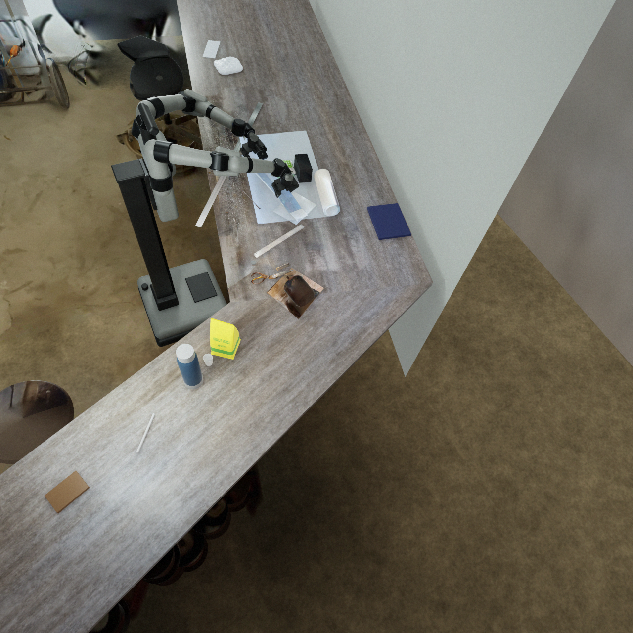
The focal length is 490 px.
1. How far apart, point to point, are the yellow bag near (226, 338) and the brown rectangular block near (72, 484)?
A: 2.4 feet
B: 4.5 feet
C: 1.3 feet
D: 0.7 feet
A
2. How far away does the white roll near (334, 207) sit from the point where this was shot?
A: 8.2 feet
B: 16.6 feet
A
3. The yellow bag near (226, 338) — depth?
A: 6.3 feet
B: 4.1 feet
A
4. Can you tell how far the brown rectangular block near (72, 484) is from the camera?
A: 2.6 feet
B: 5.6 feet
B
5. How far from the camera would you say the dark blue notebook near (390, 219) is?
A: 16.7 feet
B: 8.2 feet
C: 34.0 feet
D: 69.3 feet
B
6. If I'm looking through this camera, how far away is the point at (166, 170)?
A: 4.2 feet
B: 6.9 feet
B
